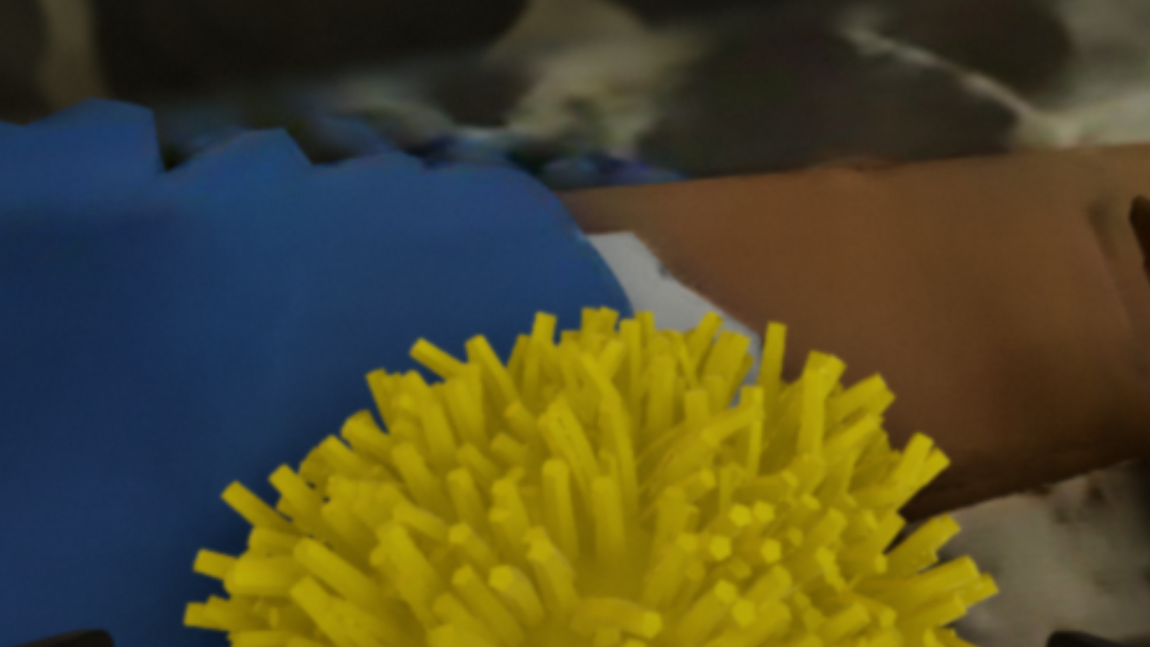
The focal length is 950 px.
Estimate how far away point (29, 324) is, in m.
0.172
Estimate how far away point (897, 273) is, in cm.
18.7
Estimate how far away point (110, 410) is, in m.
0.160
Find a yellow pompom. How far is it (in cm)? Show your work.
Position in the image: (578, 629)
Edges: (230, 641), (963, 641)
Span in the image = 963 − 230 = 733 px
True span ≈ 8.7 cm
Depth = focal length × true span ÷ span in the image = 950 × 8.7 ÷ 733 = 11.3 cm
